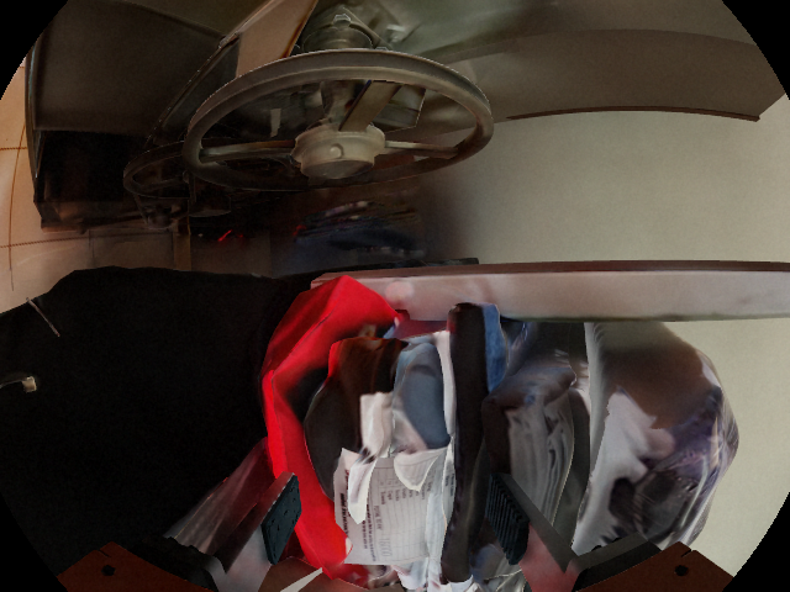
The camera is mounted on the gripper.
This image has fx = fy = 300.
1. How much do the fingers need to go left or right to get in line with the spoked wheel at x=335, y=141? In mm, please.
60 left
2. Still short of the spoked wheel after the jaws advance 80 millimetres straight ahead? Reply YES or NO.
YES
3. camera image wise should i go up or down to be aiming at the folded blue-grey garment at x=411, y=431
up
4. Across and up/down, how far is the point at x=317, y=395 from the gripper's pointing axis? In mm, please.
38 left, then 47 up
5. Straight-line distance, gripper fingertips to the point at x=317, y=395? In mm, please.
63
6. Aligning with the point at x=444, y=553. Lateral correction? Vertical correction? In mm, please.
33 right, then 72 down
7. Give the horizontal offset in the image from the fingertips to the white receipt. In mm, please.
6 right
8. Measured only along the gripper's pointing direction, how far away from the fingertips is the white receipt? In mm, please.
21
